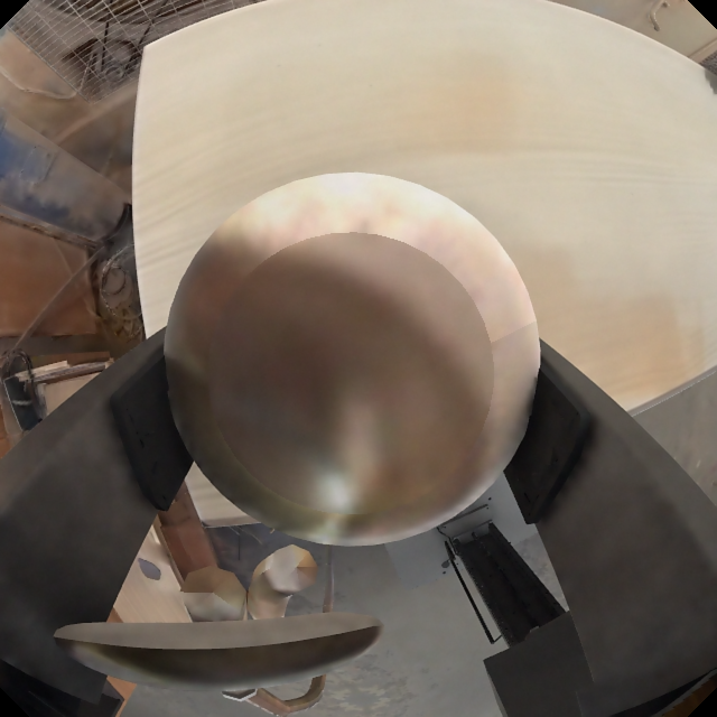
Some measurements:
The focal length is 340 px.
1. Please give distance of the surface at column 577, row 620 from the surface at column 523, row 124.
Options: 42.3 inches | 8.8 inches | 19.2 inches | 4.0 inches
8.8 inches
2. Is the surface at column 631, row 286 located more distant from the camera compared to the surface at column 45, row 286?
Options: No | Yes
No
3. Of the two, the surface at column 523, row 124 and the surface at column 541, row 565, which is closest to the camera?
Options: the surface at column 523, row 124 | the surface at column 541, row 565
the surface at column 523, row 124
